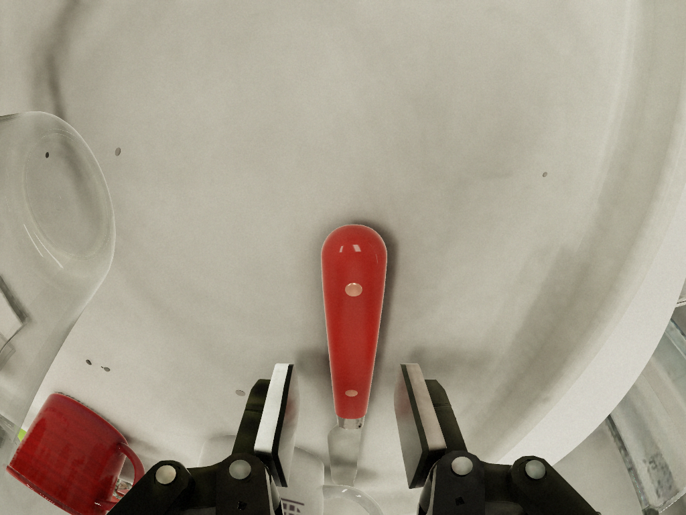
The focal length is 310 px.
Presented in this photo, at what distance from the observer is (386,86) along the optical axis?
6.6 cm

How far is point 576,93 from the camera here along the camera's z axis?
62 millimetres

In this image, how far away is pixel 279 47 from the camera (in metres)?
0.06

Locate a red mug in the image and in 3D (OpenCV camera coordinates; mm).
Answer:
(53, 454), at (-187, 127, 108)

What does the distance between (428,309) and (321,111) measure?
0.07 m

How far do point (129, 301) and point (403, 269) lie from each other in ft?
0.33

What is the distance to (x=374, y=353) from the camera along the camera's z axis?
9.9cm

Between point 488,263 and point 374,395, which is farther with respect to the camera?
point 374,395

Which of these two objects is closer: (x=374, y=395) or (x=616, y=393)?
(x=374, y=395)

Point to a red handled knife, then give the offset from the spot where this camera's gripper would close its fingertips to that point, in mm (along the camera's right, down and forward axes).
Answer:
[361,271], offset (3, -41, -25)

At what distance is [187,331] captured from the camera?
10.6 cm

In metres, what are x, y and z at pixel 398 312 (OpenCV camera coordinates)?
(0.018, 0.018, 0.101)

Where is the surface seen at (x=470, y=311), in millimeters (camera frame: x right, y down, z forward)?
(44, 19, 101)

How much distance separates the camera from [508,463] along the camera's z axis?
0.20m

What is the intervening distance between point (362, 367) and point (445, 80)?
0.09 m

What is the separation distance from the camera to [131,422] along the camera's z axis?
155mm

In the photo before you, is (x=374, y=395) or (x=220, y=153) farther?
(x=374, y=395)

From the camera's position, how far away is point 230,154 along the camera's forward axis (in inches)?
2.90
